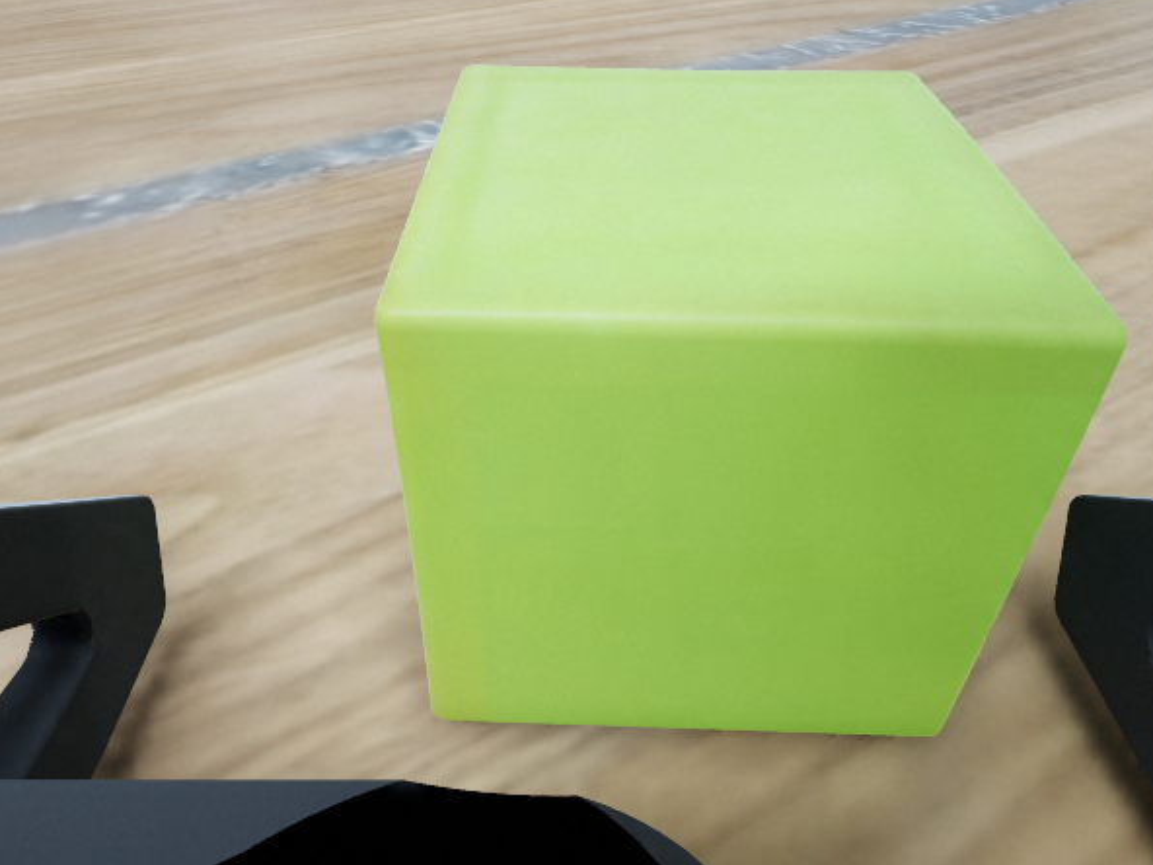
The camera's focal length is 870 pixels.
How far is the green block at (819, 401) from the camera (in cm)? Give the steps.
Actual size: about 5.4 cm
Edge pixels: (386, 391), (1096, 409)
Size in the image = sqrt((1096 - 386)^2 + (409 - 391)^2) = 710 px
Distance = focal length * actual size / size in the image = 870 * 5.4 / 710 = 6.6 cm
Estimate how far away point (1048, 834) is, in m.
0.085
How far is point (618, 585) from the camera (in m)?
0.079
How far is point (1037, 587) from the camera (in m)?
0.109
